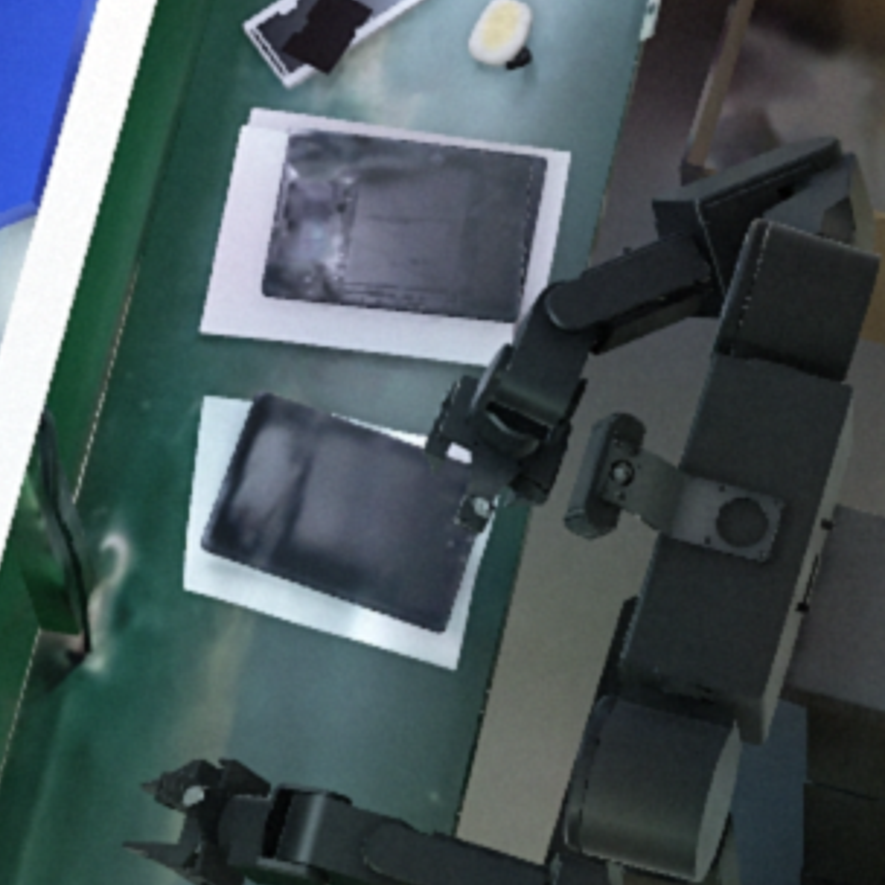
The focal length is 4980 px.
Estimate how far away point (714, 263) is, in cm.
412.5
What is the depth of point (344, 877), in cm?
400.8
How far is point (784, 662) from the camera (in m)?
3.789
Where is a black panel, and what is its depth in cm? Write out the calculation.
Pixel: (435, 202)
Edge pixels: (273, 211), (526, 238)
Size in the image = sqrt((526 - 273)^2 + (238 - 211)^2) = 254 px
Real size ≈ 22.5 cm
Distance = focal length * real size / size in the image = 4980 * 22.5 / 254 = 441.1 cm
